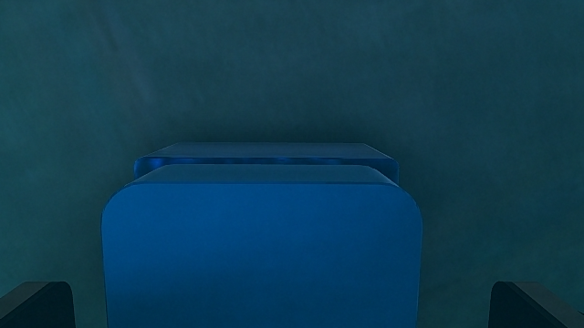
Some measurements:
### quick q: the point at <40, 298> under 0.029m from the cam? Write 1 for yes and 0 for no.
0

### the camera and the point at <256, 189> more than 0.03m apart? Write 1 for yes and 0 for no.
1

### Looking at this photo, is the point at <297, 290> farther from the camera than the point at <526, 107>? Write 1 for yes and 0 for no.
0

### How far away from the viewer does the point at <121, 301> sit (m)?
0.075m

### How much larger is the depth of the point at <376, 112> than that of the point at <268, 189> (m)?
0.057m

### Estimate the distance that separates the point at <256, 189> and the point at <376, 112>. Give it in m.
0.070m

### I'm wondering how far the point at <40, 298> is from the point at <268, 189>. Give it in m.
0.045m

